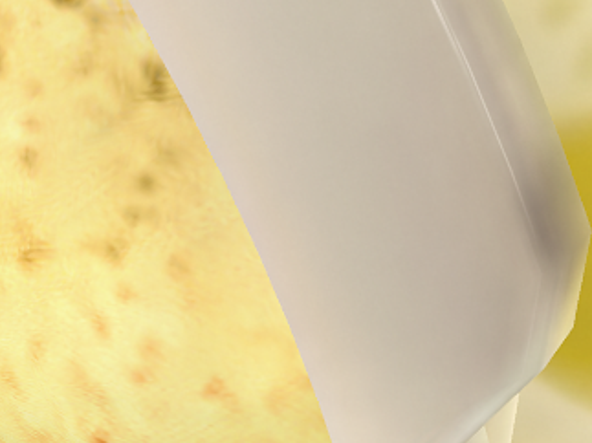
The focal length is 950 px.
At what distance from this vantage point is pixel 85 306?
15.3cm

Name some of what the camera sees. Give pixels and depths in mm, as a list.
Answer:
- translucent plastic bowl (363,213): 59 mm

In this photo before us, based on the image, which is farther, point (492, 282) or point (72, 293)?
point (72, 293)

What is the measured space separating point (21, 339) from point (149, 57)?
5.4 centimetres

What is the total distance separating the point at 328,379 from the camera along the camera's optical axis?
65 mm

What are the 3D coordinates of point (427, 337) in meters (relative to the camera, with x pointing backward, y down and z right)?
(-0.059, 0.007, 0.008)

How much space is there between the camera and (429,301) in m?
0.058

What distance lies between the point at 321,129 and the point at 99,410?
11.3 centimetres

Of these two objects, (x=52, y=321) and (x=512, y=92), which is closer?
(x=512, y=92)

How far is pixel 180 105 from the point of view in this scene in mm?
139

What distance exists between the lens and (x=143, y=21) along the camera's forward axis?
0.063 m

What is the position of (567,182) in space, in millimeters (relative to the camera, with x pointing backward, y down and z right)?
(-58, -2, 17)

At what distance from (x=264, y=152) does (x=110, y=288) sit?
9.2 centimetres

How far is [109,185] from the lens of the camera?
0.478 feet

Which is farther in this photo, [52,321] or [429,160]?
[52,321]

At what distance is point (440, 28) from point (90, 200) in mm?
103

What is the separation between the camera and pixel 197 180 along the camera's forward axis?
0.458ft

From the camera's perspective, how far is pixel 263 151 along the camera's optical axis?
0.202ft
